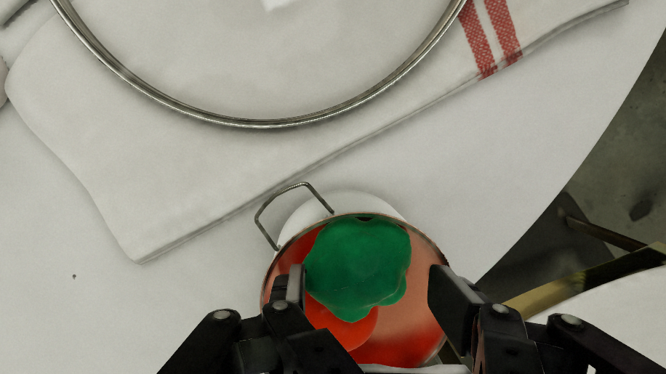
Along the camera's viewing axis, the point at (7, 318) is 21.4 centimeters out.
Measured in 3D, the distance from the point at (608, 225) to the point at (132, 239) is 120.1 centimeters.
Taking depth into account, the point at (7, 318) and the point at (81, 237) are 8.3 centimeters apart.
Along the camera's viewing axis, the point at (132, 239) is 20.6 centimeters out.
Between the point at (235, 356) and the point at (467, 123), the object deeper in the scene is the point at (467, 123).
The point at (608, 225) has a depth from the camera of 102.5 centimeters.
